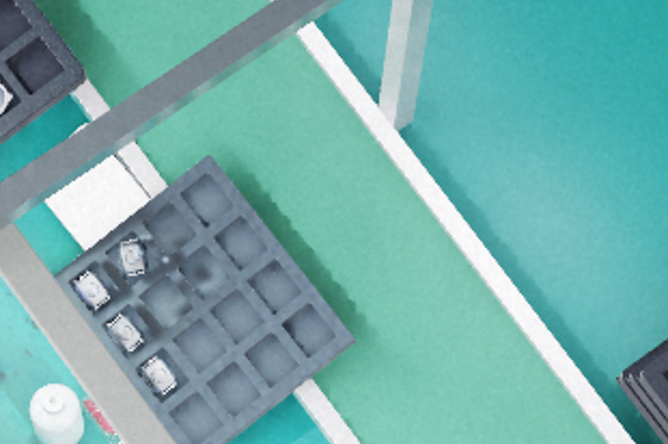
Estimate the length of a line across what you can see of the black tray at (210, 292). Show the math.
Physical size ≈ 35.7 cm
Edge pixels: (129, 217), (276, 404)
Size in pixels = √((276 - 129)² + (404 - 217)²) = 238 px
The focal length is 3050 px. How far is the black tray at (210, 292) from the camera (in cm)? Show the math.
Depth = focal length · physical size / size in pixels = 3050 · 35.7 / 238 = 457.5 cm
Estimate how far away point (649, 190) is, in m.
4.653
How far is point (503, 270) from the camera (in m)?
4.605
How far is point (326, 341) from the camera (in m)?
4.488
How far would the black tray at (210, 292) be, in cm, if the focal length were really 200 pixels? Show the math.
Depth = focal length · physical size / size in pixels = 200 · 35.7 / 238 = 30.0 cm
